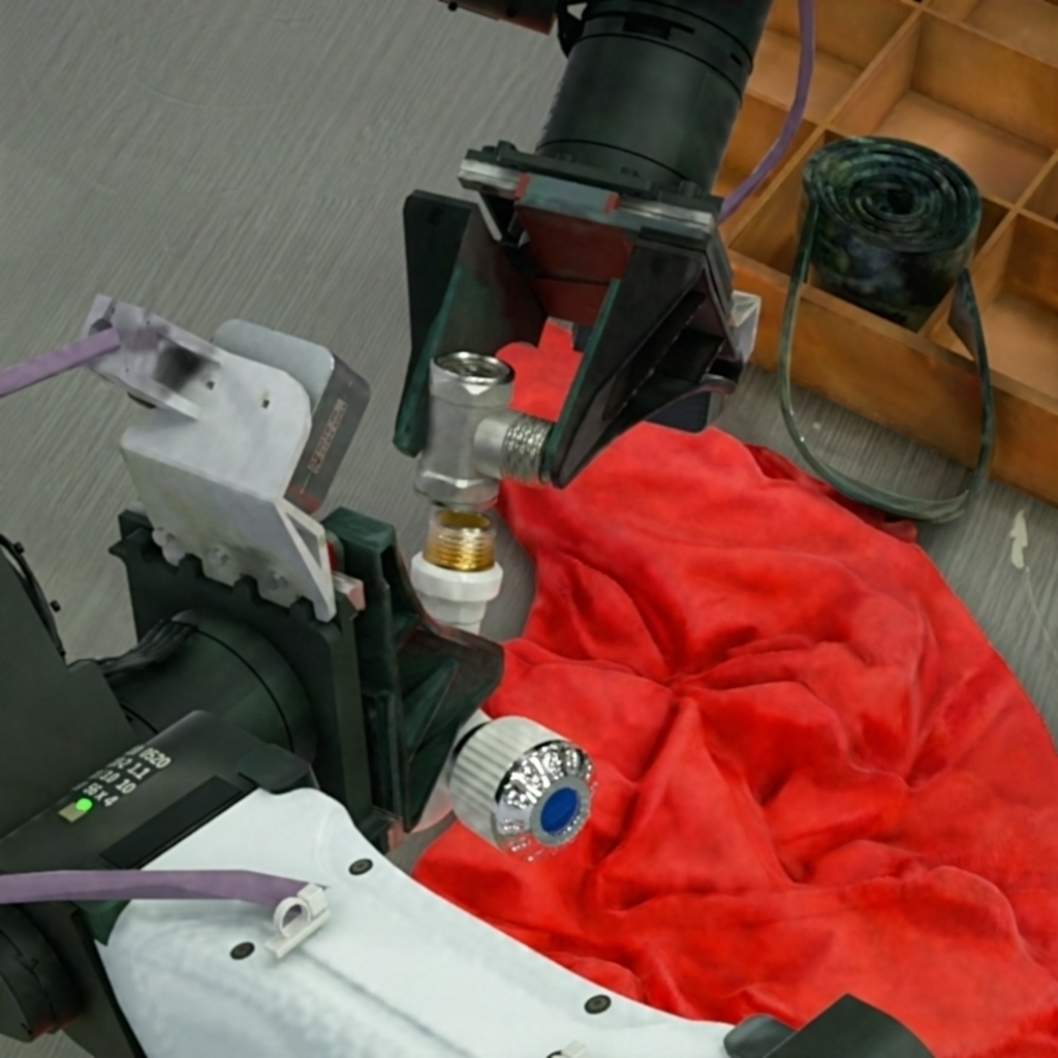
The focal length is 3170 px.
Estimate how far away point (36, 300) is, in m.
1.272
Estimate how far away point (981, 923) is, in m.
1.046
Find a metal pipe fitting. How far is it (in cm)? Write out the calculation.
Pixel: (462, 387)
Opposite edges: (478, 510), (499, 359)
Size in the image = √((499 − 478)² + (510 − 359)²) = 152 px
Real size ≈ 4.5 cm
Depth = focal length × real size ÷ size in the image = 3170 × 4.5 ÷ 152 = 93.8 cm
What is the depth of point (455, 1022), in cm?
64.2
